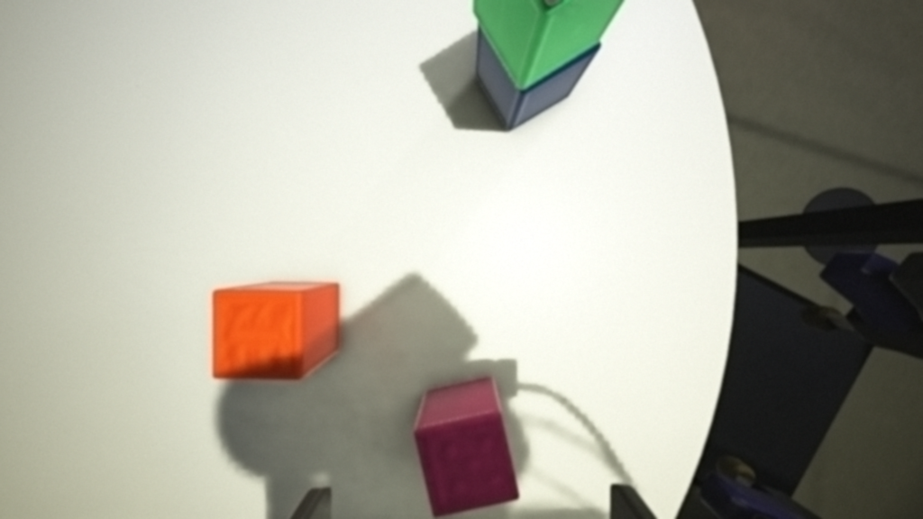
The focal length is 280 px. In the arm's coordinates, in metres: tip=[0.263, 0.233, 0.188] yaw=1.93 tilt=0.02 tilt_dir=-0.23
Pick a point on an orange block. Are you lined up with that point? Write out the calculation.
Orange block: at (303, 315)
Spot straight below the gripper: (466, 361)
Error right in the image ≈ -0.095 m
Error up in the image ≈ 0.045 m
Image right, in the arm's axes = (cos(yaw), sin(yaw)) = (cos(1.93), sin(1.93)) = (-0.352, 0.936)
Image up, in the arm's axes = (-sin(yaw), cos(yaw)) = (-0.936, -0.352)
Move = error right * image right + error up * image up = -0.095 * (-0.352, 0.936) + 0.045 * (-0.936, -0.352) = (-0.009, -0.105) m
Goal = tip + move = (0.263, 0.233) + (-0.009, -0.105) = (0.254, 0.128) m
Length of the move = sqrt((-0.009)^2 + (-0.105)^2) = 0.105 m
Lined up (within 0.02 m)? 0.105 >= 0.02, so no
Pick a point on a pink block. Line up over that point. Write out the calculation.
Pink block: at (479, 446)
Spot straight below the gripper: (466, 361)
Error right in the image ≈ 0.006 m
Error up in the image ≈ -0.029 m
Image right, in the arm's axes = (cos(yaw), sin(yaw)) = (cos(1.93), sin(1.93)) = (-0.352, 0.936)
Image up, in the arm's axes = (-sin(yaw), cos(yaw)) = (-0.936, -0.352)
Move = error right * image right + error up * image up = 0.006 * (-0.352, 0.936) + (-0.029) * (-0.936, -0.352) = (0.025, 0.016) m
Goal = tip + move = (0.263, 0.233) + (0.025, 0.016) = (0.288, 0.249) m
Length of the move = sqrt(0.025^2 + 0.016^2) = 0.030 m
Lined up before the move (within 0.02 m)? 0.030 >= 0.02, so no
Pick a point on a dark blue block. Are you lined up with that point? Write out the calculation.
Dark blue block: at (516, 104)
Spot straight below the gripper: (466, 361)
Error right in the image ≈ 0.031 m
Error up in the image ≈ 0.173 m
Image right, in the arm's axes = (cos(yaw), sin(yaw)) = (cos(1.93), sin(1.93)) = (-0.352, 0.936)
Image up, in the arm's axes = (-sin(yaw), cos(yaw)) = (-0.936, -0.352)
Move = error right * image right + error up * image up = 0.031 * (-0.352, 0.936) + 0.173 * (-0.936, -0.352) = (-0.173, -0.032) m
Goal = tip + move = (0.263, 0.233) + (-0.173, -0.032) = (0.090, 0.201) m
Length of the move = sqrt((-0.173)^2 + (-0.032)^2) = 0.176 m
Lined up (within 0.02 m)? 0.176 >= 0.02, so no
